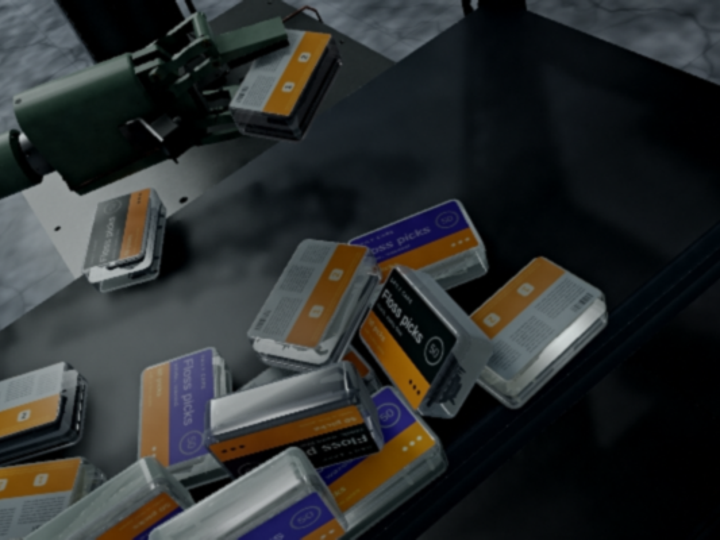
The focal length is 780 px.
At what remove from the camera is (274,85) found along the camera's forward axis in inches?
22.57

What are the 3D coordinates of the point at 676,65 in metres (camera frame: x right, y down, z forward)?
(0.608, -0.394, 1.498)

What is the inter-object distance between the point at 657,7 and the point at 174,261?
137.2cm

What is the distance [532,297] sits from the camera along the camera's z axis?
0.48 metres

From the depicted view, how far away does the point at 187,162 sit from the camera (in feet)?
3.60

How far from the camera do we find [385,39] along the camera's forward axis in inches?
72.96

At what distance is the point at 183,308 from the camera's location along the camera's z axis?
60.5 centimetres

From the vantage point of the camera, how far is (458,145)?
2.097 feet

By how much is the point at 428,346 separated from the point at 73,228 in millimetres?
766

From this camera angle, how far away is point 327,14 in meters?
2.01

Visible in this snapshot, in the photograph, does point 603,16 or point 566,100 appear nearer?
point 566,100

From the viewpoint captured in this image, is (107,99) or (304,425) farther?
(107,99)

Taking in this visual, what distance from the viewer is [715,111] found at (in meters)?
0.58

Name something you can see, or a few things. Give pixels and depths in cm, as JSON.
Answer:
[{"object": "clear floss pick box", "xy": [318, 294], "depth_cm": 49.0}]

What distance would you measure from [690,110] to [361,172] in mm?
260

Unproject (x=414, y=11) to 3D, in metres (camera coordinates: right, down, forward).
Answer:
(0.132, -0.631, 1.901)

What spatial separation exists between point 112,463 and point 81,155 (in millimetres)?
239

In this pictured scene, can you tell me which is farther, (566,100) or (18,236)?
(18,236)
